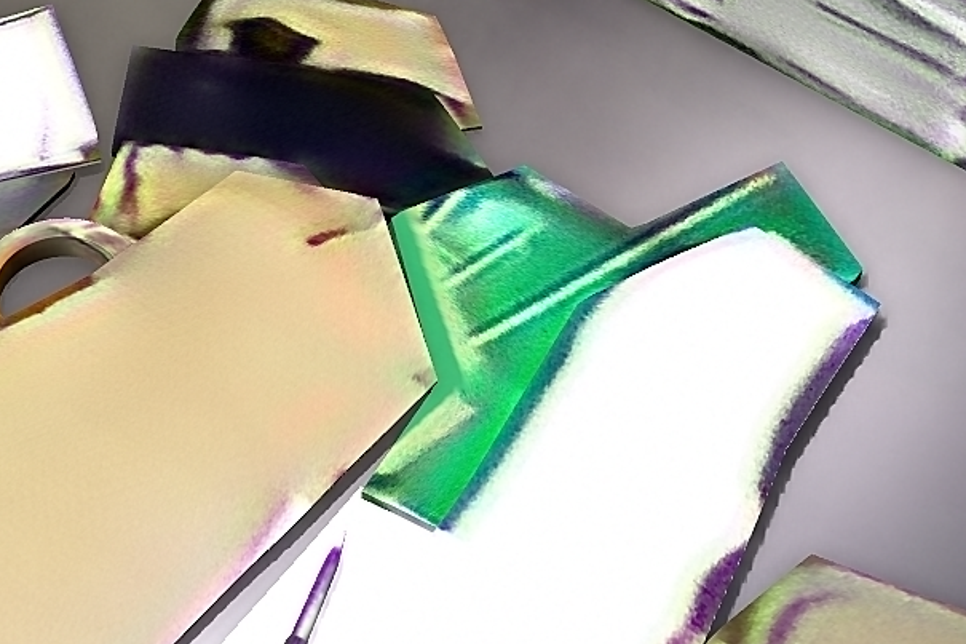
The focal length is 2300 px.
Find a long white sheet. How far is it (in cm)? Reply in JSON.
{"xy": [625, 577], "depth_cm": 87.4}
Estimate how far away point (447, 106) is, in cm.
104.0
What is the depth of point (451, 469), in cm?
90.8
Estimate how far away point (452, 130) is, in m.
1.026
